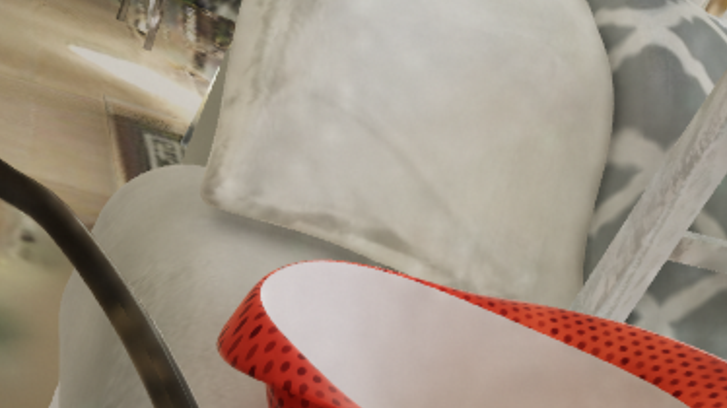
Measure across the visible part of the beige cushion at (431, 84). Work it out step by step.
Actual size: about 30.5 cm
Edges: (233, 39), (611, 125)
Size in pixels = sqrt((611 - 233)^2 + (125 - 39)^2) = 388 px
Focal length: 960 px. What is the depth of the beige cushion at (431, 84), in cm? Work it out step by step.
Depth = focal length * actual size / size in pixels = 960 * 30.5 / 388 = 75.5 cm
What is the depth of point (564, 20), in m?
0.771
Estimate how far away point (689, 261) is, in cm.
69.8
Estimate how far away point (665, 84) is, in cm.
77.6
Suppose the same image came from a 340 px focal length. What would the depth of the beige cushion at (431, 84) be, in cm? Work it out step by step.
Depth = focal length * actual size / size in pixels = 340 * 30.5 / 388 = 26.7 cm
